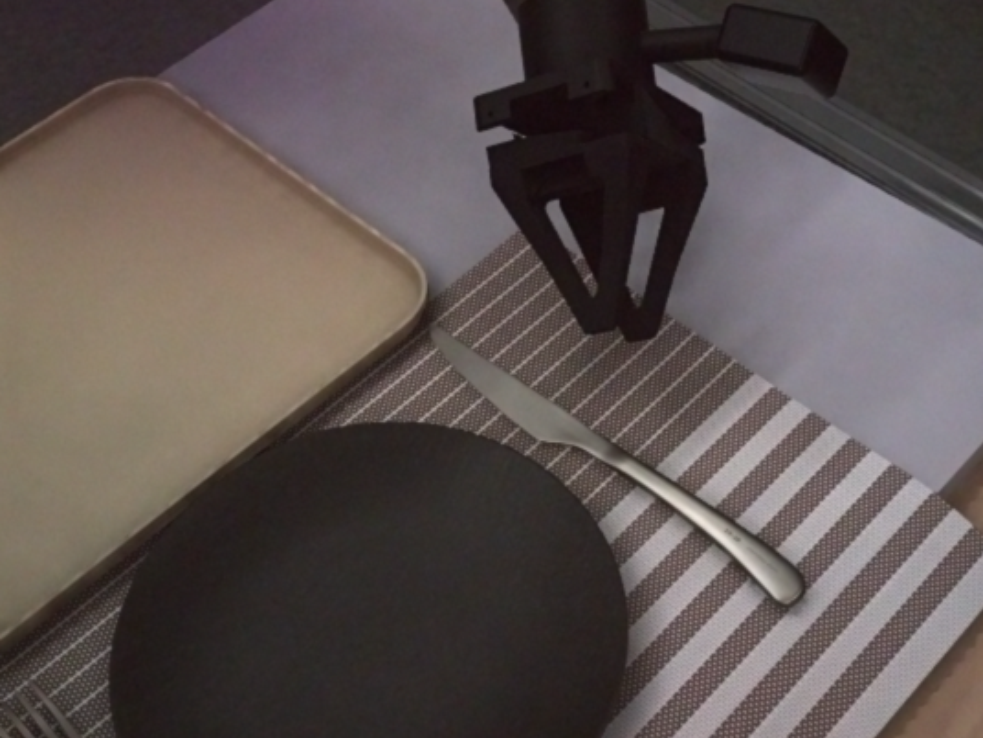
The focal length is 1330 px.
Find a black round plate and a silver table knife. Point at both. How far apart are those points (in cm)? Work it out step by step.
Black round plate: pixel (342, 570), depth ~ 57.4 cm
Silver table knife: pixel (551, 423), depth ~ 62.0 cm
Difference in the image plane ~ 11.0 cm
Depth difference = 62.0 - 57.4 = 4.6 cm
Distance = sqrt(difference in the image plane**2 + depth difference**2) = sqrt(11.0**2 + 4.6**2) = 11.9 cm
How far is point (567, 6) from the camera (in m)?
0.56
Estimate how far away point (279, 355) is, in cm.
64.9
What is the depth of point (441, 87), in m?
0.76
